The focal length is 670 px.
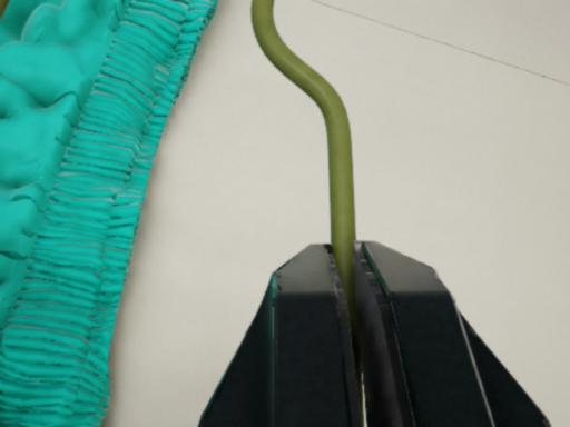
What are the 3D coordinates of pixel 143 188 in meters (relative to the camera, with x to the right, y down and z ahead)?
(-0.052, -0.009, 0.245)

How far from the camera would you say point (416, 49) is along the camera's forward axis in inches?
12.82

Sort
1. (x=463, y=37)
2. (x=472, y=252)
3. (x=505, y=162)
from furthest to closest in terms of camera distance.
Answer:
(x=463, y=37)
(x=505, y=162)
(x=472, y=252)

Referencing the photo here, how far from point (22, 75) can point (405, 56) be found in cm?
17.4

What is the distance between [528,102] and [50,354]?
24.5 centimetres

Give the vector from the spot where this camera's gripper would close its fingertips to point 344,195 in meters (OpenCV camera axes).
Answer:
(0.001, -0.010, 0.001)

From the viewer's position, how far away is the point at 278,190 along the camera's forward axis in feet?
0.876

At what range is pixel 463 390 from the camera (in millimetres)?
63

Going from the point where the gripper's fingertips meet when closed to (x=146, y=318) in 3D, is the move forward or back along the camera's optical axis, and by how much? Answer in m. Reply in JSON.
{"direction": "forward", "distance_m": 0.121}

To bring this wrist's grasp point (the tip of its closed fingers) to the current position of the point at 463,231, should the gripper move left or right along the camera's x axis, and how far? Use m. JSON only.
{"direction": "right", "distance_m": 0.065}

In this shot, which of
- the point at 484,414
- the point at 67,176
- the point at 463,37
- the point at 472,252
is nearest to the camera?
the point at 484,414

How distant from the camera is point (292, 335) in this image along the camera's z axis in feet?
0.234

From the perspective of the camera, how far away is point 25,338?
0.662 ft

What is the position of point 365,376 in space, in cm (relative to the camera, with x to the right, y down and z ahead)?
(1.1, 2.3, 9.2)

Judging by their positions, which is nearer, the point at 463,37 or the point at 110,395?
the point at 110,395

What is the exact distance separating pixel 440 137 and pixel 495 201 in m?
0.038

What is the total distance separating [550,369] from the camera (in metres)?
0.253

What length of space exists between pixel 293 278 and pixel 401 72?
0.249 m

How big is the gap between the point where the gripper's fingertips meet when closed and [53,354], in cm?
12.8

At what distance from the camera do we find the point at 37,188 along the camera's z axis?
23.0 cm

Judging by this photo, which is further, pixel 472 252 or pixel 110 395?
pixel 472 252

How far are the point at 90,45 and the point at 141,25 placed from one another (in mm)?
22

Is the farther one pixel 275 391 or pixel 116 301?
pixel 116 301

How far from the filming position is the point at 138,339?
0.738 feet

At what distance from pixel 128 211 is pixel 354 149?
0.342 feet

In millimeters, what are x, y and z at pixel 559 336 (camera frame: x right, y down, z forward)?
(107, 48, 262)

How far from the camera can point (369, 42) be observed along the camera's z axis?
0.321m
